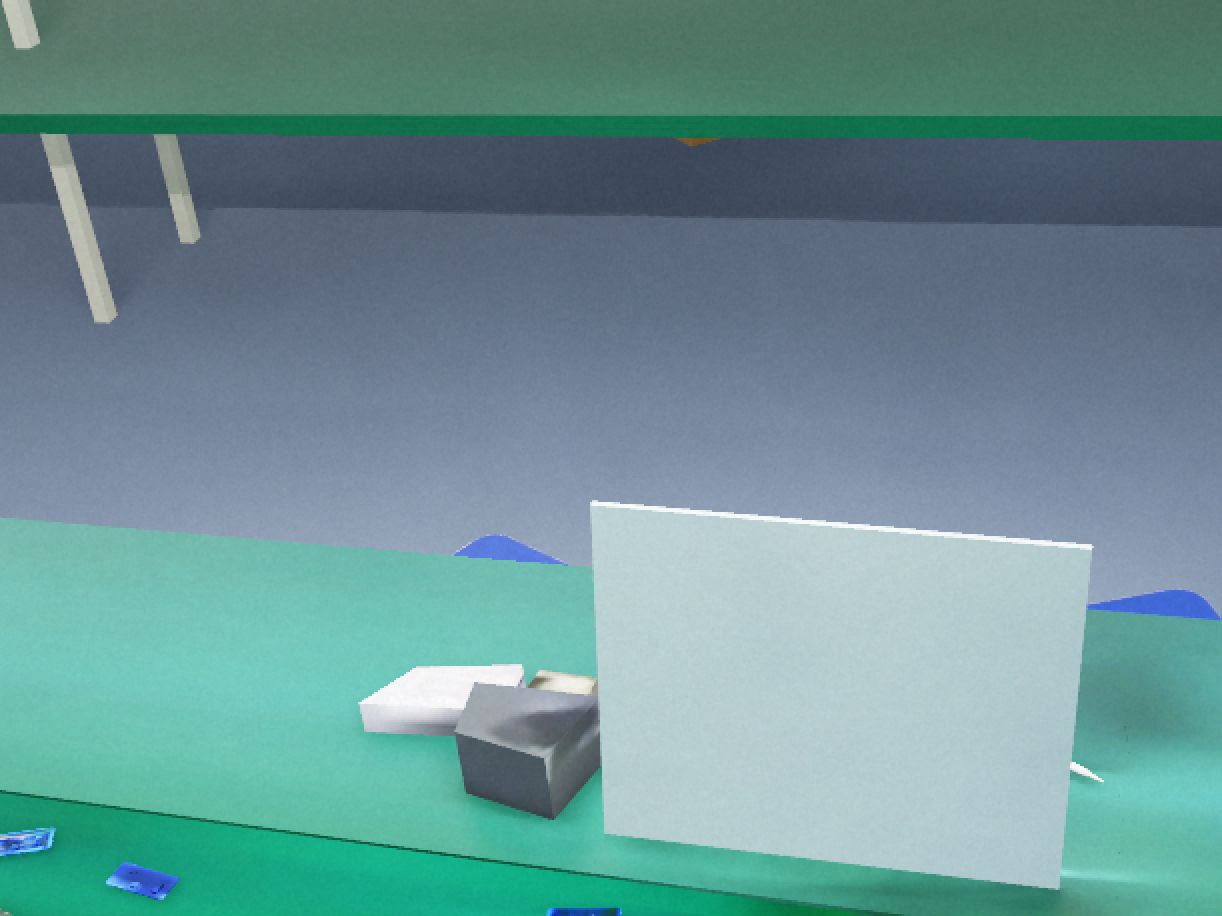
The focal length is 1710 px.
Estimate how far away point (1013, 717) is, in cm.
132.6
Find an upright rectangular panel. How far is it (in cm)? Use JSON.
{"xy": [857, 719], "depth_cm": 138.1}
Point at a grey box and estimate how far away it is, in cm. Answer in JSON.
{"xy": [501, 757], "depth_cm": 156.9}
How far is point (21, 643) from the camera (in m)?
1.913
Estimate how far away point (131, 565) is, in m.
2.020
